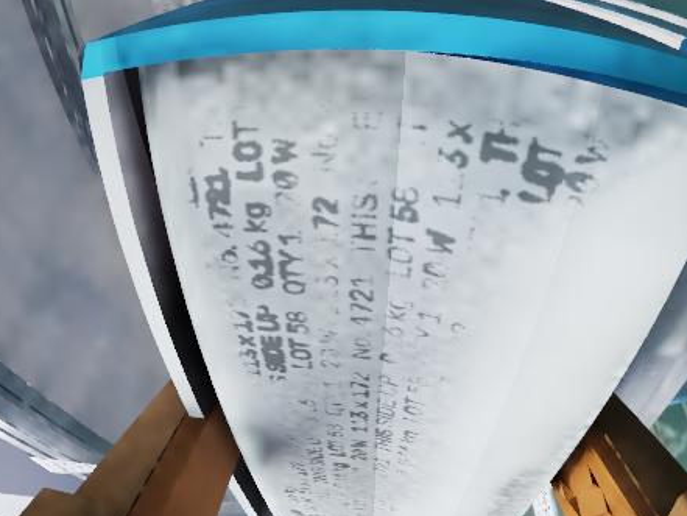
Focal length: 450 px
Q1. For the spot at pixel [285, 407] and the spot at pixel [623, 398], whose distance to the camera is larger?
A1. the spot at pixel [623, 398]

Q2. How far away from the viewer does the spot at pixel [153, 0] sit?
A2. 435mm

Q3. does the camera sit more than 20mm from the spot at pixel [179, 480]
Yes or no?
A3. yes

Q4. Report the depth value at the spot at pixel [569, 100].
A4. 22mm

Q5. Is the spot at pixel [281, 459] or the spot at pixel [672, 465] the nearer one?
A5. the spot at pixel [672, 465]

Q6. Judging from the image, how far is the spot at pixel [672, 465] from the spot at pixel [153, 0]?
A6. 573mm

